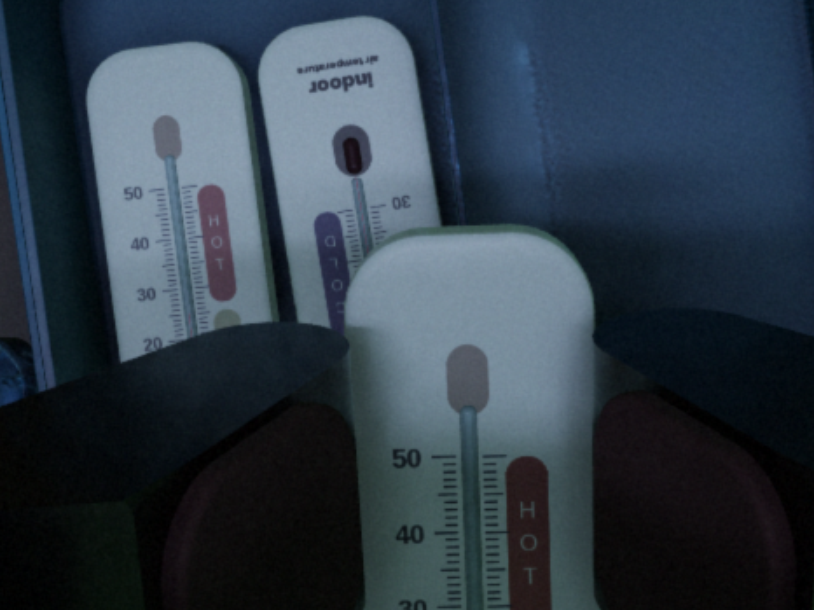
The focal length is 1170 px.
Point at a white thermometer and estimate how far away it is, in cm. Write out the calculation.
Position in the image: (203, 201)
Edges: (99, 209), (261, 187)
Size in the image = √((261 - 99)² + (209 - 187)²) = 163 px
True size ≈ 3.1 cm
Distance = focal length · true size / size in the image = 1170 · 3.1 / 163 = 22.3 cm
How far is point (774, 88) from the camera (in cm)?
23.6
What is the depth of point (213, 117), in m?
0.23
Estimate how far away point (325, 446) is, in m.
0.12
